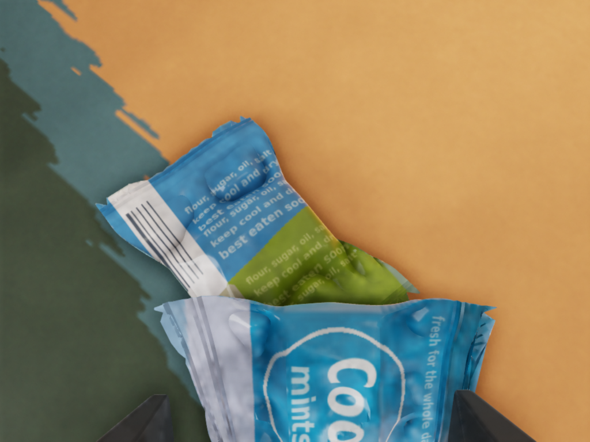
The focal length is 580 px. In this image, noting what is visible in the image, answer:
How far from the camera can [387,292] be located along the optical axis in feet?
0.41

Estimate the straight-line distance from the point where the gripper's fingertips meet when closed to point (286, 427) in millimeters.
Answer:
5

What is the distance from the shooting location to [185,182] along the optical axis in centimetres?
13.4

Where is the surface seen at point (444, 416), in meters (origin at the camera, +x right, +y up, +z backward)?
(0.031, -0.040, -0.119)

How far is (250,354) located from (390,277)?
0.04 metres

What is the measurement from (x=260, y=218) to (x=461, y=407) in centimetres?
5.4

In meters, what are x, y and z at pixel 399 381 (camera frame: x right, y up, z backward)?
(0.021, -0.032, -0.115)

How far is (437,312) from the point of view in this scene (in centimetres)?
10.8

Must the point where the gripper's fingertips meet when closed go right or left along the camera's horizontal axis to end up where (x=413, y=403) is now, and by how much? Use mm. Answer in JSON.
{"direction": "right", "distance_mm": 21}

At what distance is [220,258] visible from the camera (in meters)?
0.12

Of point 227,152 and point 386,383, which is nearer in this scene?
point 386,383

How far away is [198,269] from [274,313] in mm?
24

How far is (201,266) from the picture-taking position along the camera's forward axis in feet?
0.41

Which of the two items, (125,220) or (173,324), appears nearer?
(173,324)

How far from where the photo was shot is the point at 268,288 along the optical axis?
123mm

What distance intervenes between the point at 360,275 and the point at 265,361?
0.03 m

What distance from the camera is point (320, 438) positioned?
10.9cm

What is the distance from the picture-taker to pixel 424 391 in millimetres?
117

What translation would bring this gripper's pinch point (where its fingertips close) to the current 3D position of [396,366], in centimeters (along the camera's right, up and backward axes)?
(1.7, 1.0, 0.0)

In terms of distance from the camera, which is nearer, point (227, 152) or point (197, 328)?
point (197, 328)

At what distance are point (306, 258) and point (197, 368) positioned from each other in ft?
0.10

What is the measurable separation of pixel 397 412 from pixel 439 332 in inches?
0.73

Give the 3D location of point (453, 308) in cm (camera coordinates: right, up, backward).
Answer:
(2.9, -1.6, -10.6)

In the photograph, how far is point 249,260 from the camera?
123 millimetres
